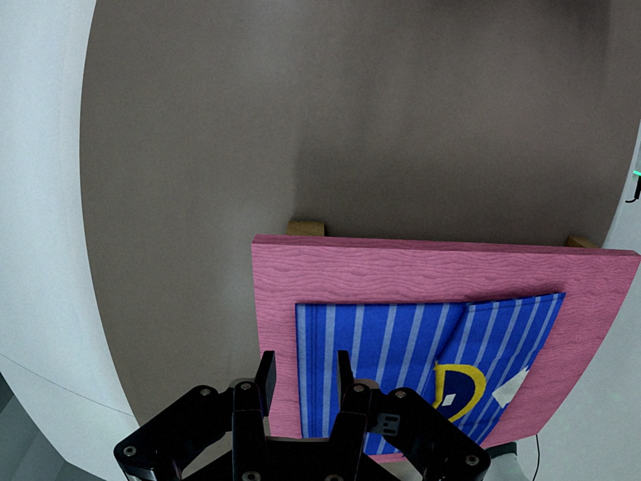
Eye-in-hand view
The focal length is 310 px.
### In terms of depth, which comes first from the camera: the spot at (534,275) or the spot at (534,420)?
spot at (534,275)

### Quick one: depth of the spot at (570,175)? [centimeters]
32.3

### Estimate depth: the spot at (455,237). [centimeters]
36.1

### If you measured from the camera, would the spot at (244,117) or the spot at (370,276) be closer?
spot at (370,276)

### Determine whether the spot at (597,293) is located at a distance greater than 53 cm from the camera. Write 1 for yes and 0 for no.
0

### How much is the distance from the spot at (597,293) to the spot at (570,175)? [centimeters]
16.2

